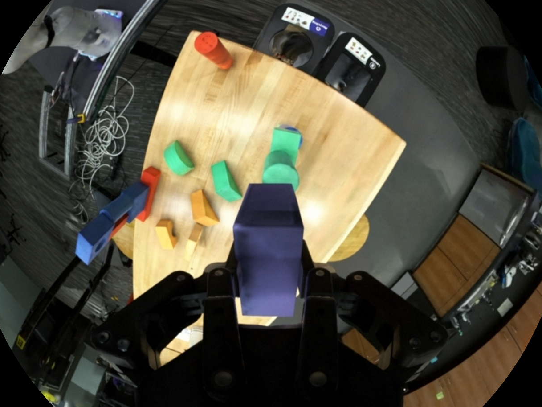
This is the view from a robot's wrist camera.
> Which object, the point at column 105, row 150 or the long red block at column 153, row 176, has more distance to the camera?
the point at column 105, row 150
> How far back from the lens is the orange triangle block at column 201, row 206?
471 mm
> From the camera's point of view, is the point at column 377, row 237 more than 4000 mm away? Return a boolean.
false
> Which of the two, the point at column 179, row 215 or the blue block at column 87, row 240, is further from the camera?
the point at column 179, row 215
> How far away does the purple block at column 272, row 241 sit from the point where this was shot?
105 mm
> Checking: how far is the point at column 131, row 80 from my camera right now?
1098 mm
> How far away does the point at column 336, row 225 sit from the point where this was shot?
544 mm
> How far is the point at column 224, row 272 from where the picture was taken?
93 mm
